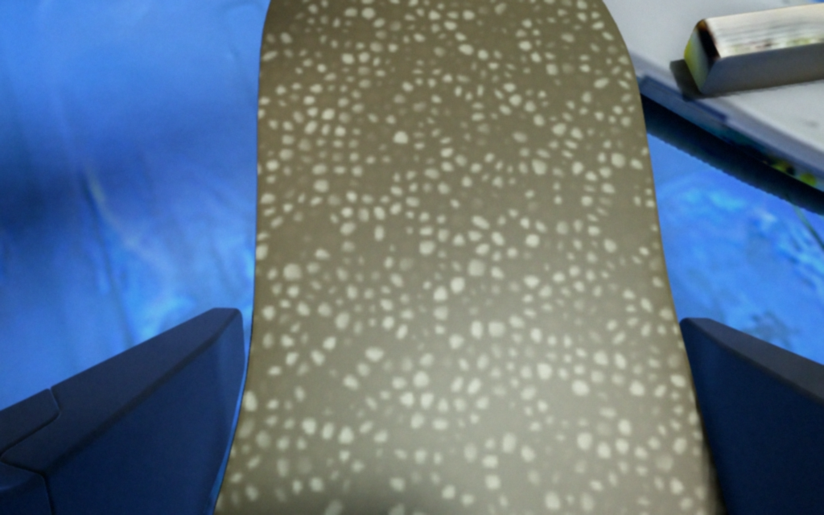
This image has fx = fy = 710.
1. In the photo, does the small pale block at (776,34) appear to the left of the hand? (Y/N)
N.
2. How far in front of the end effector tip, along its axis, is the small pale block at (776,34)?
~5.4cm.
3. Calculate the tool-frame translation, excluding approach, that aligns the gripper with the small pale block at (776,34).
Right: 7.0cm, then up: 4.2cm.
